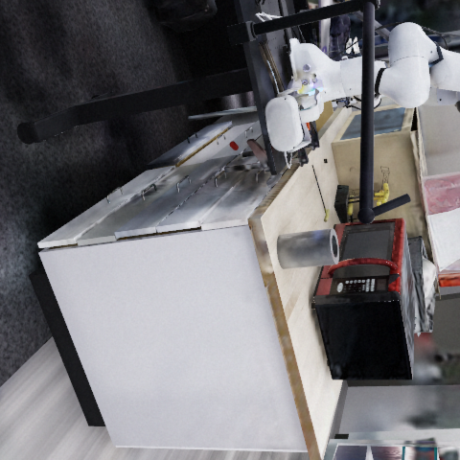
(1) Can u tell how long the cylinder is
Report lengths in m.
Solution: approx. 0.18 metres
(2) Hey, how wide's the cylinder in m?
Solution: approx. 0.10 metres
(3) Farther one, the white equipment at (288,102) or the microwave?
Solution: the microwave
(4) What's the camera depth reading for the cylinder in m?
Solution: approx. 1.59 metres
